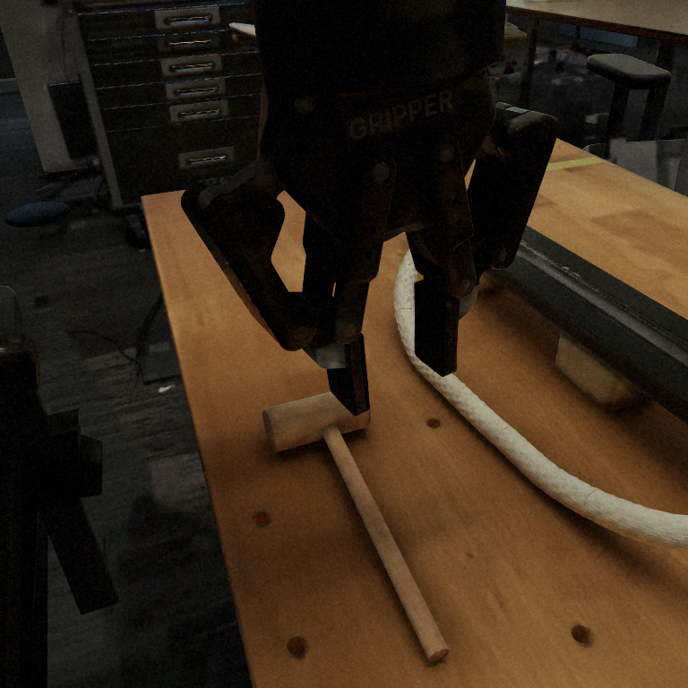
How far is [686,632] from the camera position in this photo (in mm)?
297

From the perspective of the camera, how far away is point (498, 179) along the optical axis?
253mm

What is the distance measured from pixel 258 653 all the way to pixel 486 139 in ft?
0.80

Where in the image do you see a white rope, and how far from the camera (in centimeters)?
(573, 494), 34.4 centimeters

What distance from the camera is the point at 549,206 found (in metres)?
0.73

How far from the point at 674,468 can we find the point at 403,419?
167 millimetres

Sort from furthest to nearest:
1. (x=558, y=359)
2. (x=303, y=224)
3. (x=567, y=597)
(x=303, y=224)
(x=558, y=359)
(x=567, y=597)

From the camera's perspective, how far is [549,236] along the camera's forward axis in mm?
660

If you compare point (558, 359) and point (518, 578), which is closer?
point (518, 578)

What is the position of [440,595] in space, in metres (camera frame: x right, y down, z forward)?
(0.048, 0.125, 0.317)

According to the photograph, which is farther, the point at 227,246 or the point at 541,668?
the point at 541,668

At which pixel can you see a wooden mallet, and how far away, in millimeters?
(310, 411), 391 millimeters

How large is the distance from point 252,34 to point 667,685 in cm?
155.0

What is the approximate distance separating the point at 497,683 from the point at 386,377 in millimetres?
229

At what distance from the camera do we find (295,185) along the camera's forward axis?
0.19 m

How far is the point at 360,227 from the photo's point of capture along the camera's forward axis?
0.664ft

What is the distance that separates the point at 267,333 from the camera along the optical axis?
20.60 inches

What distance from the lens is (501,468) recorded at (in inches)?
15.27

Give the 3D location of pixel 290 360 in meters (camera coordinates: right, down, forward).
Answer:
(-0.041, 0.013, 0.490)
